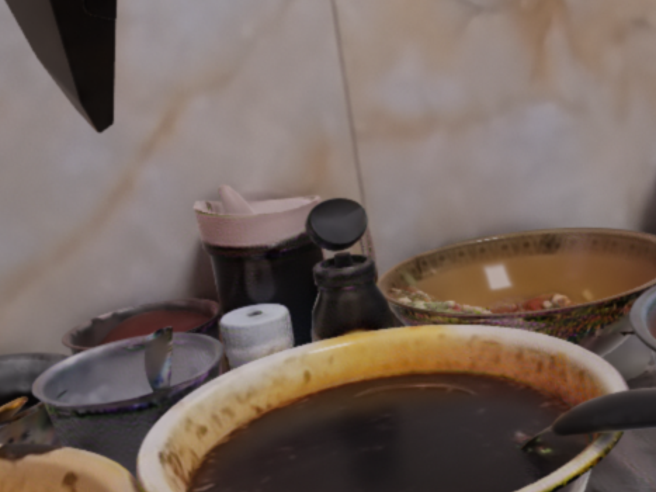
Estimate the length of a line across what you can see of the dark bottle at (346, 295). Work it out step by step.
Actual span ≈ 5.0 cm
Opposite edges: (339, 253), (353, 333)
Apparent span = √((353 − 339)² + (333 − 253)²) = 81 px
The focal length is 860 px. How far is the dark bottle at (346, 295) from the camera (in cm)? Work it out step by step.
Depth = focal length × actual span ÷ apparent span = 860 × 5.0 ÷ 81 = 53.1 cm
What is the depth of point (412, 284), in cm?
65.8
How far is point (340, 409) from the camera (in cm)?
47.4
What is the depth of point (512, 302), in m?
0.68
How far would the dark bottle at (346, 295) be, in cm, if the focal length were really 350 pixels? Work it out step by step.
Depth = focal length × actual span ÷ apparent span = 350 × 5.0 ÷ 81 = 21.6 cm
